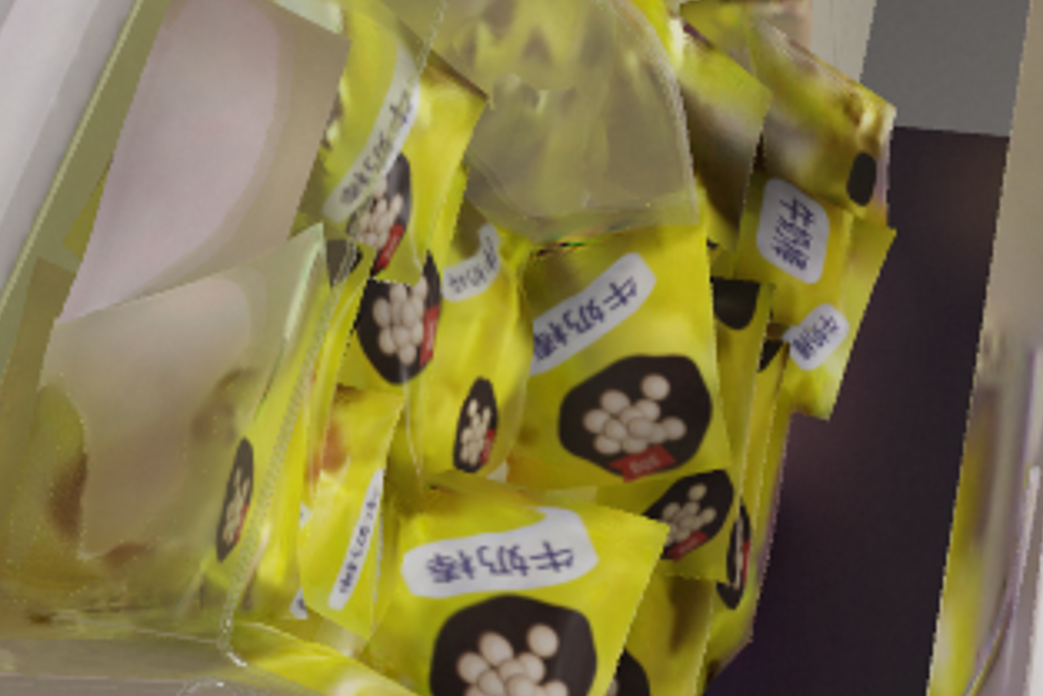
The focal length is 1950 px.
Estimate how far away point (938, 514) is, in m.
1.045
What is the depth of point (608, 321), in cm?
66.0
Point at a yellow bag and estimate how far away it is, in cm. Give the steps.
Position in the image: (608, 331)
Endpoints: (533, 350), (712, 332)
Span in pixels = sqrt((712 - 533)^2 + (350 - 332)^2) = 180 px
Physical span ≈ 6.3 cm
Distance from the camera = focal length * physical span / span in pixels = 1950 * 6.3 / 180 = 68.2 cm
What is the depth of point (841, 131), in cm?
75.6
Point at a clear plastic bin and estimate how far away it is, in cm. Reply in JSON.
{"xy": [1, 461], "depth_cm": 49.4}
